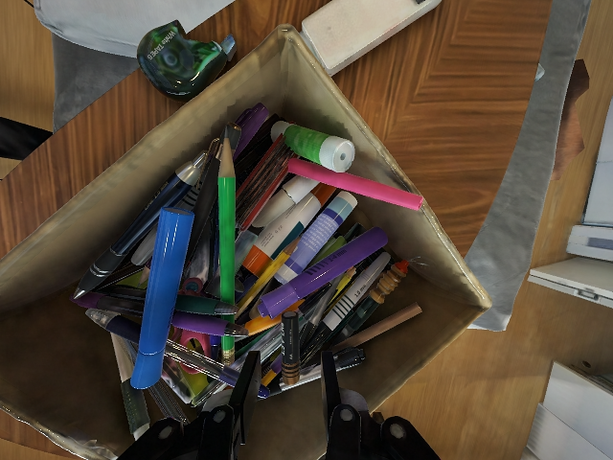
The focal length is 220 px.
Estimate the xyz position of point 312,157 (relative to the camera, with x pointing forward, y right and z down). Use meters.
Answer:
(0.144, 0.004, -0.047)

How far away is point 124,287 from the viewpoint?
0.182m

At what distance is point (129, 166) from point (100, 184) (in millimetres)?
15

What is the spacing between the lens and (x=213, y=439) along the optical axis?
8.2cm

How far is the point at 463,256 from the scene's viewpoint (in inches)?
10.21

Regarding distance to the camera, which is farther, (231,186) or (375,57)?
(375,57)

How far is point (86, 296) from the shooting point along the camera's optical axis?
163 millimetres

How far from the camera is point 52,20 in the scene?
0.430 meters

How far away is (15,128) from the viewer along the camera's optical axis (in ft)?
1.813

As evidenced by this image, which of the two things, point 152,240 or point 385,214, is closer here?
point 152,240

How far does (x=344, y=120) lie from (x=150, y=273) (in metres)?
0.143

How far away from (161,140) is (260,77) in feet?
0.196

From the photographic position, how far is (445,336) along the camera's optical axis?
0.480 feet

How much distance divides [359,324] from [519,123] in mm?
278

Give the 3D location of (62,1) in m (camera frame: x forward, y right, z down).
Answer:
(0.406, -0.446, -0.418)

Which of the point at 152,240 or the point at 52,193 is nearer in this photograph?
the point at 152,240

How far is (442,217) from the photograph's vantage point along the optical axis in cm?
24.8

